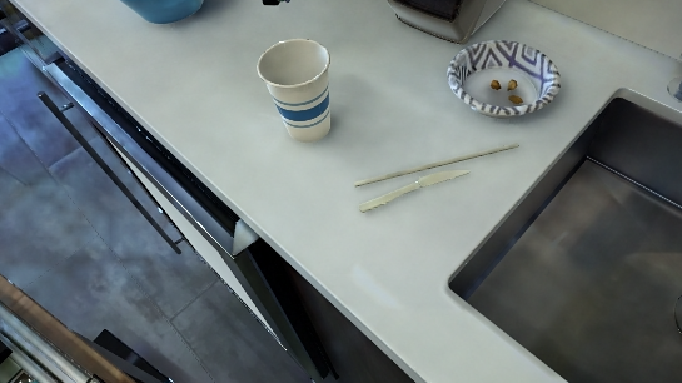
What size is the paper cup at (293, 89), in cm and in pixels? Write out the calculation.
True size ≈ 12.9 cm
Opposite edges: (293, 38), (293, 138)
Size in pixels = 138 − 38 = 100 px
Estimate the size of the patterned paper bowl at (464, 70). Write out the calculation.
True size ≈ 14.8 cm
Opposite edges: (447, 79), (560, 79)
Size in pixels = 560 − 447 = 113 px
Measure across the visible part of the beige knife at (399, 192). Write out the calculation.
True size ≈ 13.6 cm
Opposite edges: (359, 207), (459, 170)
Size in pixels = √((459 − 359)² + (207 − 170)²) = 107 px
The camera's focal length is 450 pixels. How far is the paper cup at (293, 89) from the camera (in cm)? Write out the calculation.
Depth = focal length × true size ÷ size in pixels = 450 × 12.9 ÷ 100 = 58.0 cm
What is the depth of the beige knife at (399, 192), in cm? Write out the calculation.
Depth = focal length × true size ÷ size in pixels = 450 × 13.6 ÷ 107 = 57.2 cm
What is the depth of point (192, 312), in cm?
140.9
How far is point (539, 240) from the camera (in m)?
0.684
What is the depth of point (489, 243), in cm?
57.2
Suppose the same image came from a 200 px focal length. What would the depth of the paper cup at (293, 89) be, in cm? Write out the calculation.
Depth = focal length × true size ÷ size in pixels = 200 × 12.9 ÷ 100 = 25.8 cm
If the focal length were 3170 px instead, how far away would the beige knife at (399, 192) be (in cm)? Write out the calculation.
Depth = focal length × true size ÷ size in pixels = 3170 × 13.6 ÷ 107 = 402.9 cm
